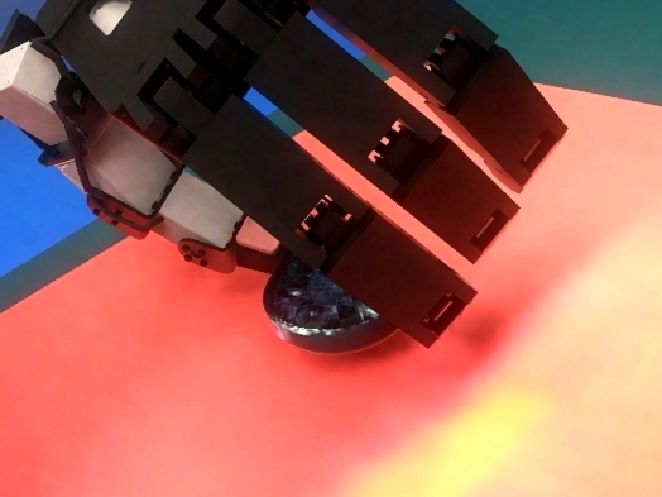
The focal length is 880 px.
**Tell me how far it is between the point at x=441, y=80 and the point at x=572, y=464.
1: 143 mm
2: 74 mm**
1

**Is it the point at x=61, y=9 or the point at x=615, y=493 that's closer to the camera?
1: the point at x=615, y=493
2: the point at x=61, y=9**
1

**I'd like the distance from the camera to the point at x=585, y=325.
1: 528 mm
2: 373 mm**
2

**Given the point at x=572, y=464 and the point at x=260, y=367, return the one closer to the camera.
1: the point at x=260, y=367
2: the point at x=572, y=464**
2

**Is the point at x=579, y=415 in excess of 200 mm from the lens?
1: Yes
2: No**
1

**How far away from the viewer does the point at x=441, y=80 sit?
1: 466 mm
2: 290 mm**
2

